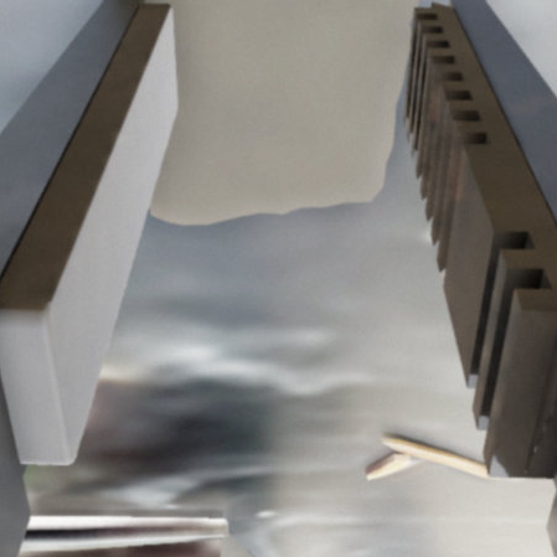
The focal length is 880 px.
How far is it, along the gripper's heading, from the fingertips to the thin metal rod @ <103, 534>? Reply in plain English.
Something like 7.0 cm.
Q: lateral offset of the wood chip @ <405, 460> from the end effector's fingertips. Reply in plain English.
That's 3.0 cm to the right.
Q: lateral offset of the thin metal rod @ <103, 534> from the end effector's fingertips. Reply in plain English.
Roughly 5.1 cm to the left.
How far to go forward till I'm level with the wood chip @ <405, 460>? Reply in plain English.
7.7 cm or so.
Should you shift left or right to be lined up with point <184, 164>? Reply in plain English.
That's left.
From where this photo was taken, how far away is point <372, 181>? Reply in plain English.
Around 13.4 cm.
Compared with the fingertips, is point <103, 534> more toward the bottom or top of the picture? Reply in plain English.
Point <103, 534> is nearer the bottom of the picture than the fingertips.
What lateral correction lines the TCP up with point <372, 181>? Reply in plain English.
Roughly 1.2 cm to the right for point <372, 181>.
